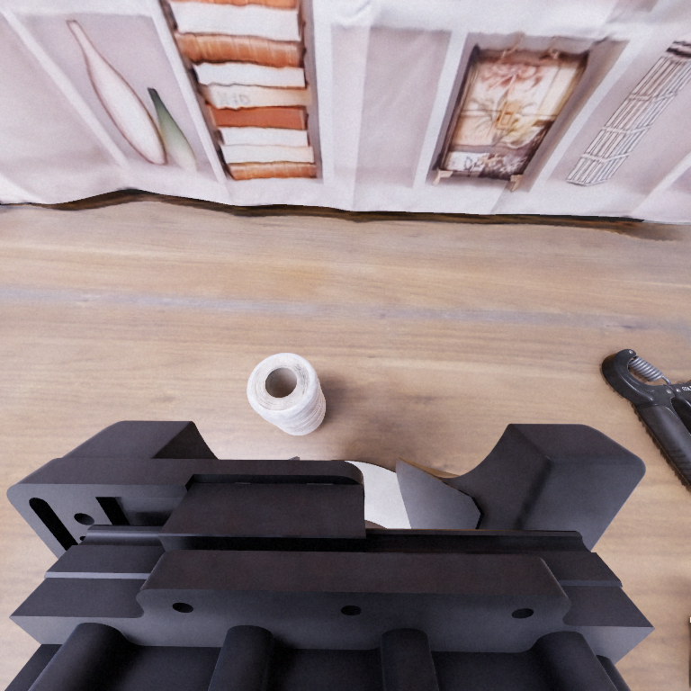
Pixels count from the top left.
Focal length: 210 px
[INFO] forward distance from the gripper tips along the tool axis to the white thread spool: 48 mm.
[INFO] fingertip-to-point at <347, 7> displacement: Left by 2 mm, up by 366 mm, forward by 213 mm.
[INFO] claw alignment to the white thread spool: Left by 47 mm, up by 36 mm.
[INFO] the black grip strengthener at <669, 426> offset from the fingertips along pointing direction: 69 mm.
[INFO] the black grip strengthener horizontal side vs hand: Right.
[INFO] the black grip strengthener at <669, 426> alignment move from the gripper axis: Right by 328 mm, down by 27 mm.
